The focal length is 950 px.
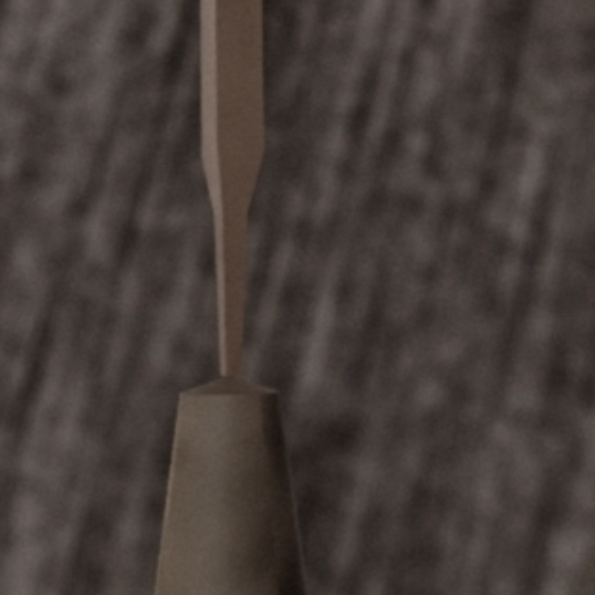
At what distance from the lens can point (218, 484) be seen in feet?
0.357

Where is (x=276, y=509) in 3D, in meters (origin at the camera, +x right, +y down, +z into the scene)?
(-0.003, 0.024, 0.111)

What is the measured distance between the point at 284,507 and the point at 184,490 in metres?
0.012

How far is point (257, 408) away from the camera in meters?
0.111

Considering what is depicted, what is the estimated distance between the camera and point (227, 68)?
0.116m

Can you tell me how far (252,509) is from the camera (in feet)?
0.358

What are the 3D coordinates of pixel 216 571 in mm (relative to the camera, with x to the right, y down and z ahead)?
(-9, 30, 107)

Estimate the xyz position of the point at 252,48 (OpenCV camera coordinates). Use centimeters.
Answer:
(-0.6, -3.2, 11.9)

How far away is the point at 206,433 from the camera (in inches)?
4.34

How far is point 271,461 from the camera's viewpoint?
111mm

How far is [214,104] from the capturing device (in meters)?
0.115

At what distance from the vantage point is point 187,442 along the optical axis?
11.1cm

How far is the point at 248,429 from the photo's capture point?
11.0 centimetres
